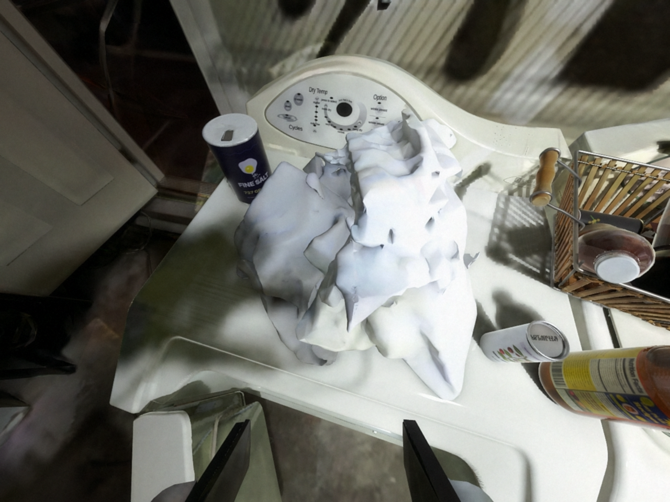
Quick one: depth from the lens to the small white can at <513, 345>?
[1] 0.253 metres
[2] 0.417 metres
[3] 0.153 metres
[1]
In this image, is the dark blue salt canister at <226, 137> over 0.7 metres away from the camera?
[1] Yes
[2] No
[2]
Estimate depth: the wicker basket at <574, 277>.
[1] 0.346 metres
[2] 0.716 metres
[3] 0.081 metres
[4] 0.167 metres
[1]
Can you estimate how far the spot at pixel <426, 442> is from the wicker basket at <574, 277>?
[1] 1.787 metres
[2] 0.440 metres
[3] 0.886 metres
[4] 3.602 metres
[2]
